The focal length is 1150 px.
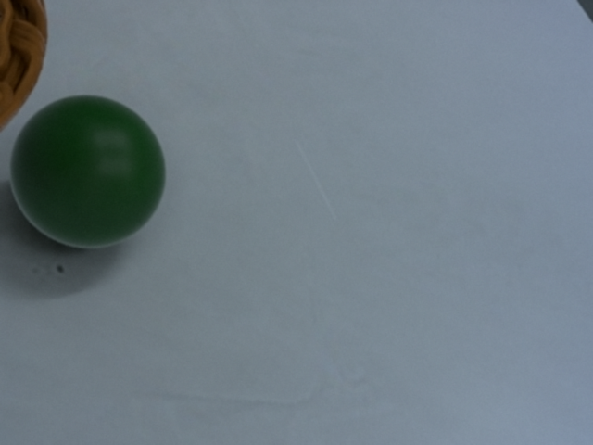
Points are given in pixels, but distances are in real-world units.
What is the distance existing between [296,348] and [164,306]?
4.1 centimetres

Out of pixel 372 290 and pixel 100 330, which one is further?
pixel 372 290

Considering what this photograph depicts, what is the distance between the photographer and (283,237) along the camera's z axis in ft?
1.196

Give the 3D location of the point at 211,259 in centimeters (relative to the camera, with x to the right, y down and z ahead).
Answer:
(-2.6, 1.1, 35.0)

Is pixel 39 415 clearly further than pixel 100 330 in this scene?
No

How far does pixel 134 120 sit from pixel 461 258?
12.6cm

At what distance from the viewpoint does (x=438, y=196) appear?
400mm

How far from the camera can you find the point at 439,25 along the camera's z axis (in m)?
0.462

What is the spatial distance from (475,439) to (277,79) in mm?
148

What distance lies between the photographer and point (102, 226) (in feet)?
1.025

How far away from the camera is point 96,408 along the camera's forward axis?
30.6 cm

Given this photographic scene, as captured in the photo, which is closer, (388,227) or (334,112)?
(388,227)

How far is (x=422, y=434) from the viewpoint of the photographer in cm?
33.5

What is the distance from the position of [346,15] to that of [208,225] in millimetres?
129

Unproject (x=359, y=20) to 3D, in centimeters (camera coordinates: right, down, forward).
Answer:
(2.4, -7.8, 44.7)

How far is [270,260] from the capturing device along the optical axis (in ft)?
1.172

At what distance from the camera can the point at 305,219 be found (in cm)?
37.3
